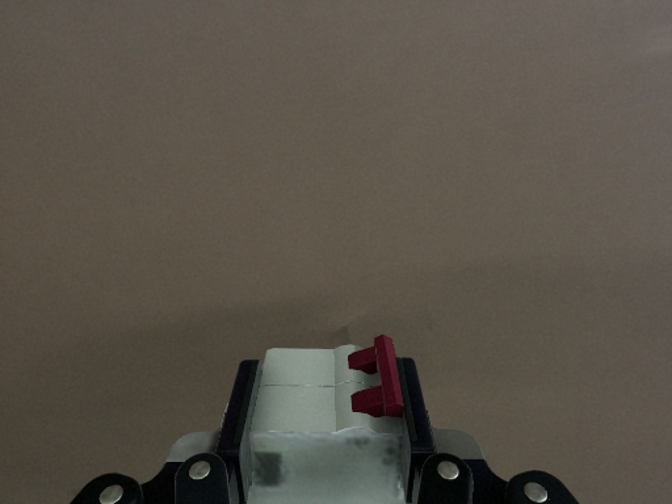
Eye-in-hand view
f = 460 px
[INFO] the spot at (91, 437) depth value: 286 mm
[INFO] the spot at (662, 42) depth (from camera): 173 mm
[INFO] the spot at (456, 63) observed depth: 178 mm
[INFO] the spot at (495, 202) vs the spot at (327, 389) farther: the spot at (495, 202)
